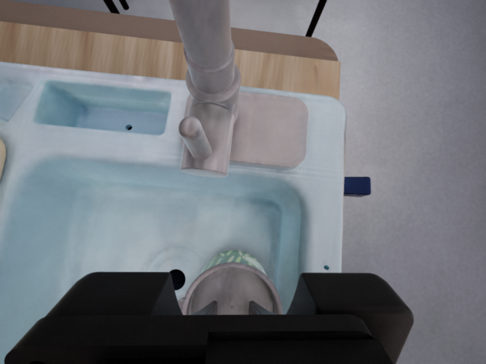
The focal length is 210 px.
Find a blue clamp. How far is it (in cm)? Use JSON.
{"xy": [356, 187], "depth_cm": 19.7}
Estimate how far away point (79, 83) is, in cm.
16.1
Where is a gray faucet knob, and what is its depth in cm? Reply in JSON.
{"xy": [202, 141], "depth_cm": 8.2}
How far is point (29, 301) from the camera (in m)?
0.16
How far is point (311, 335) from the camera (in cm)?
3.6
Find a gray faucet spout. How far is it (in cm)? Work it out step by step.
Pixel: (216, 73)
Edge pixels: (183, 47), (233, 43)
Span in the image = √((233 − 183)² + (47 − 43)²) = 50 px
Physical span ≈ 2.2 cm
Distance = focal length × physical span ÷ span in the image = 210 × 2.2 ÷ 50 = 9.2 cm
